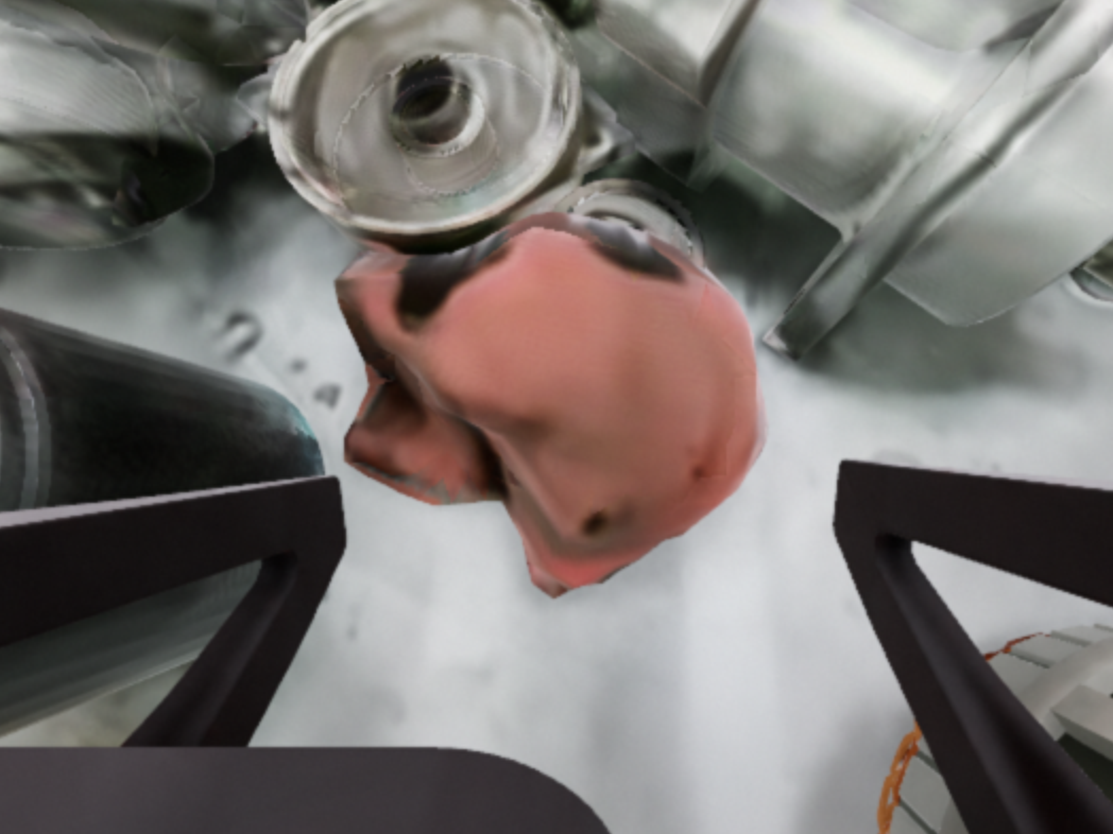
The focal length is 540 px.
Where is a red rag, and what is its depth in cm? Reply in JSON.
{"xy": [593, 465], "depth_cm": 10.9}
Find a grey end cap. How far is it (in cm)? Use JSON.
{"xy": [487, 77], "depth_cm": 18.1}
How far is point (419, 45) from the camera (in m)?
0.176
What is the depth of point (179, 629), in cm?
11.2
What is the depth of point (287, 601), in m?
0.080
